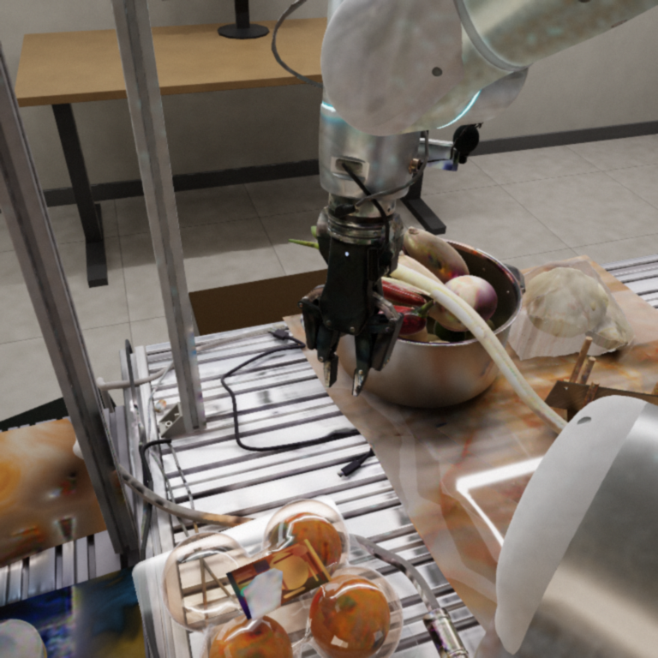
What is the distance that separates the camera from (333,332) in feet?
2.39

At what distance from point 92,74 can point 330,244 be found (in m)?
1.71

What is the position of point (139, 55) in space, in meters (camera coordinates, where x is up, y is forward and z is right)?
(0.241, 0.558, -0.167)

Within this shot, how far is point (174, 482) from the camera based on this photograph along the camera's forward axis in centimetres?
79.3

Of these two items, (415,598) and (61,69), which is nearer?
(415,598)

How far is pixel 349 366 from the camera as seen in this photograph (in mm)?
920

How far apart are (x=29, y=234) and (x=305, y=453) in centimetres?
44.4

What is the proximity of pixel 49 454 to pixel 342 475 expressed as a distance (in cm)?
45.8

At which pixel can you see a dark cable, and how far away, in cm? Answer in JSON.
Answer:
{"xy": [283, 333], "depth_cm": 100.4}

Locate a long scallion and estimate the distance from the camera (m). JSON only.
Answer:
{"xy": [477, 325], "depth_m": 0.802}

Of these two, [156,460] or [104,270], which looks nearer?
[156,460]

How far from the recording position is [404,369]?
0.85 meters

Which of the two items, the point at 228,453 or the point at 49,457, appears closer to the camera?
the point at 228,453

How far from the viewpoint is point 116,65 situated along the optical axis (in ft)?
6.92

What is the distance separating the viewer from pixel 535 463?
0.83m

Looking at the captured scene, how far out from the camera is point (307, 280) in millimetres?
1478

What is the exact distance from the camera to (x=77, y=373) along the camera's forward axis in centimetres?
63.0

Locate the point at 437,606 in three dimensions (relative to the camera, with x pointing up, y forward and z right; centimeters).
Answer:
(-27.0, 61.7, 10.5)

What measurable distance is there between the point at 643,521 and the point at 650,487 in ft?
0.04
